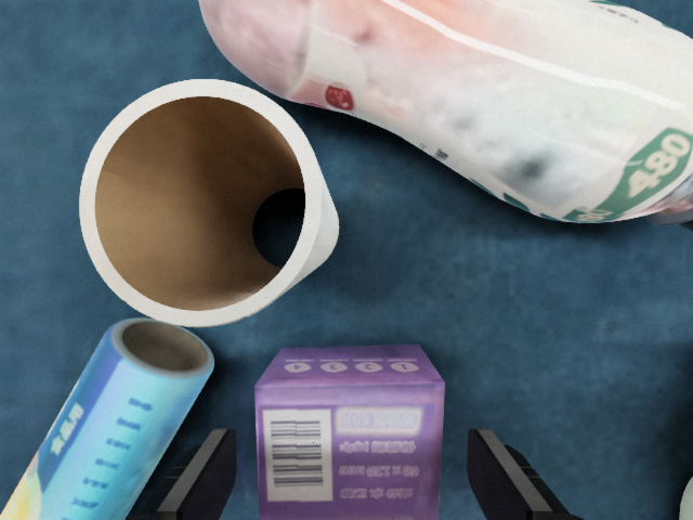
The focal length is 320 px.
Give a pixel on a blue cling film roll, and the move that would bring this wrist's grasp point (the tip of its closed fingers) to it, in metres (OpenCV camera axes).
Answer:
[80,476], offset (-0.100, 0.010, -0.005)

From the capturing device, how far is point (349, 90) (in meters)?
0.111

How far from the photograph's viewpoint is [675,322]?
0.515ft

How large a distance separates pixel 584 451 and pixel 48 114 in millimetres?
315

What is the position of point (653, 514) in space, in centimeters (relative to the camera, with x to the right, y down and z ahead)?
(15.8, 13.1, 16.2)

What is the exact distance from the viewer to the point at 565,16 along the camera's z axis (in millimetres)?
89

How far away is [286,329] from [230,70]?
0.129 metres

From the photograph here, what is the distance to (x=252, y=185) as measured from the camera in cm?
12.7

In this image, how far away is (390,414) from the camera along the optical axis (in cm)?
11.5

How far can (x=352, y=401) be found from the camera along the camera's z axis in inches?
4.53

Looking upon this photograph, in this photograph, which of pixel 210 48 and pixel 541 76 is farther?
pixel 210 48

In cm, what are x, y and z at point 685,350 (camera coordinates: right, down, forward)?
(17.0, 4.5, 15.8)

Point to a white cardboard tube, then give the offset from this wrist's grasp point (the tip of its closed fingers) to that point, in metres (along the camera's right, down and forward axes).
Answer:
[219, 156], offset (-0.038, -0.099, -0.034)

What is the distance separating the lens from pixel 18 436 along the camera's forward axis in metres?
0.162

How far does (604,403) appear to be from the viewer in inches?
6.28

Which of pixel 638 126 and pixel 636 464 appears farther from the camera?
pixel 636 464

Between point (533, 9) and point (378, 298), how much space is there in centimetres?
11.9

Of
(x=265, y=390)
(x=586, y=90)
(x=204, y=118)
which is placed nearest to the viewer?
(x=204, y=118)

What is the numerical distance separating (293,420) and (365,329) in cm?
5.7
